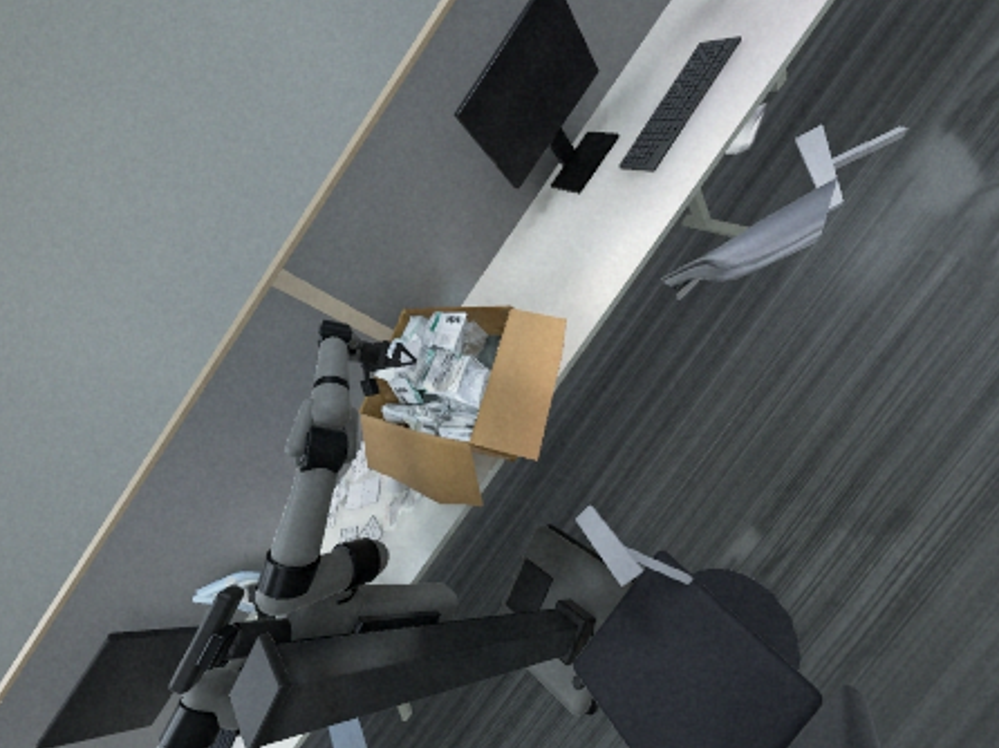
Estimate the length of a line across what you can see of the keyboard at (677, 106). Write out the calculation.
True size ≈ 44.2 cm
Edges: (635, 170), (723, 38)
Apparent size = sqrt((723 - 635)^2 + (170 - 38)^2) = 159 px
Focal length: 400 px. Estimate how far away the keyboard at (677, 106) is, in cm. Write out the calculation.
Distance from the camera = focal length * true size / apparent size = 400 * 44.2 / 159 = 111.2 cm
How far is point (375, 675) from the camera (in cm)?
74.3
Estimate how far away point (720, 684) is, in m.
0.94
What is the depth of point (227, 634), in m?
0.69
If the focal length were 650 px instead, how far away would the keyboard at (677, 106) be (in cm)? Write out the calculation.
Distance from the camera = focal length * true size / apparent size = 650 * 44.2 / 159 = 180.7 cm
